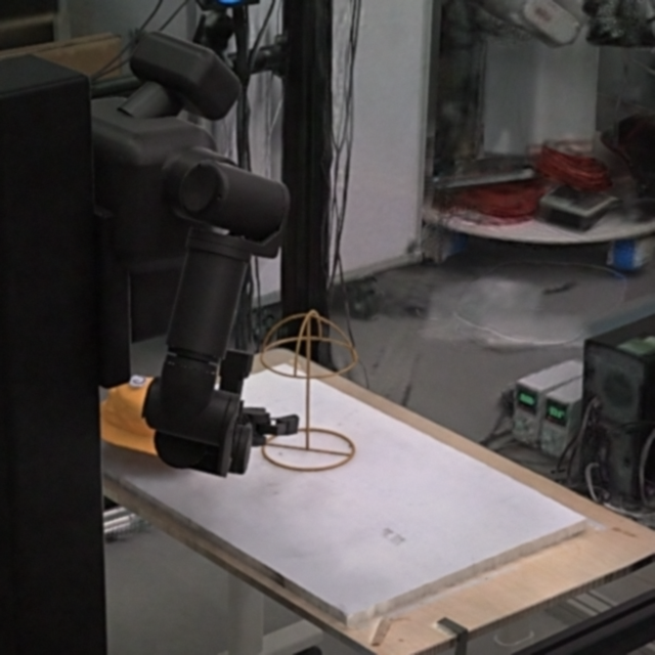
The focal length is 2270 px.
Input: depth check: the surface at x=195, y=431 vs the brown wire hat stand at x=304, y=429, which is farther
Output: The brown wire hat stand at x=304, y=429.
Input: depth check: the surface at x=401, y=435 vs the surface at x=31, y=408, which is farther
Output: The surface at x=401, y=435.
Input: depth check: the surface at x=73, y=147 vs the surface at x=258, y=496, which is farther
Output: The surface at x=258, y=496.
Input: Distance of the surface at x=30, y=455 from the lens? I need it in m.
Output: 3.23 m.
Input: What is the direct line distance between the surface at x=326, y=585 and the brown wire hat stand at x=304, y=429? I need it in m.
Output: 0.54 m.
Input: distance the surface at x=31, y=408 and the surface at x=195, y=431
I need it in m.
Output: 0.25 m.
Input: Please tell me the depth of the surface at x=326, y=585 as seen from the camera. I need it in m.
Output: 3.44 m.
